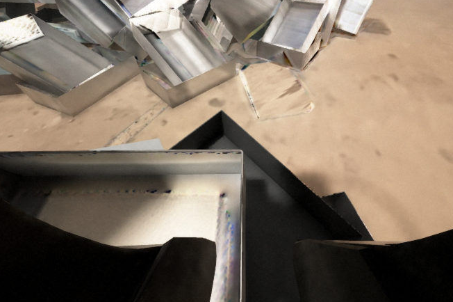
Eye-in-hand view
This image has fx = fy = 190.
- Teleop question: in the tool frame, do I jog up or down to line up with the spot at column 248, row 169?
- down
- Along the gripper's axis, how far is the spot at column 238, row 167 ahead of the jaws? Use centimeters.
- 7.2 cm
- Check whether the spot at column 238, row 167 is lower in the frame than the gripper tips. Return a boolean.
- false
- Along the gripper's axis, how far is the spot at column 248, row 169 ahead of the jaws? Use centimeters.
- 16.2 cm
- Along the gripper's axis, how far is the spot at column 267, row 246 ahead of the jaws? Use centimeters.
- 10.7 cm
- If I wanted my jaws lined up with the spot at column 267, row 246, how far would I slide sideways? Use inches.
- right 0.8 in
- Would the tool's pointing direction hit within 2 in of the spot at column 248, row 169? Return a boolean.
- true
